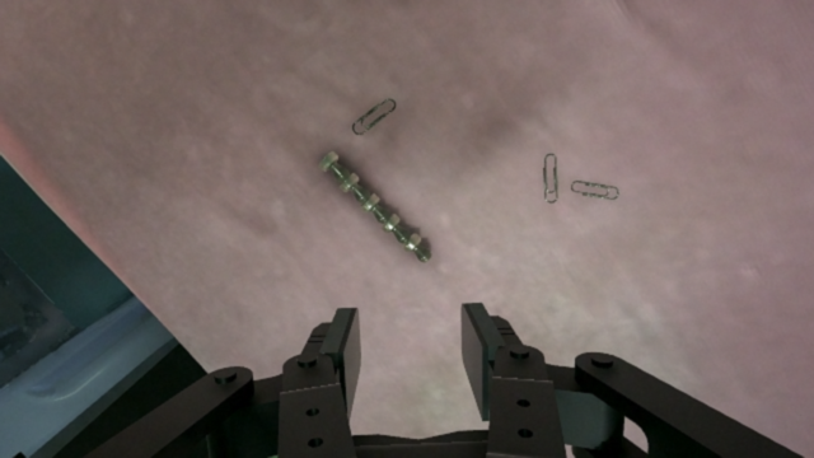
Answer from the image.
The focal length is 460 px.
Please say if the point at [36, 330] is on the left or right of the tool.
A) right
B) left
B
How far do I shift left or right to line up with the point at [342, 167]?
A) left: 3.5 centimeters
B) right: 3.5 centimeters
A
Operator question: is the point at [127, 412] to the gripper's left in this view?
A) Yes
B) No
A
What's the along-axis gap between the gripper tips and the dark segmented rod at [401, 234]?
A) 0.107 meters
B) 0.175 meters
A
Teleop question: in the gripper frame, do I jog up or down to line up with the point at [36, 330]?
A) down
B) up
A
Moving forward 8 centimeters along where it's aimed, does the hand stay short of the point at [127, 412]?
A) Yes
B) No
A
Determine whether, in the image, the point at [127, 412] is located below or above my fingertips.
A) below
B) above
A
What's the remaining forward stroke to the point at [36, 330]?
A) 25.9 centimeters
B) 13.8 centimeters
A
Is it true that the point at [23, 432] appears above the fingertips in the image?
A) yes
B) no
B
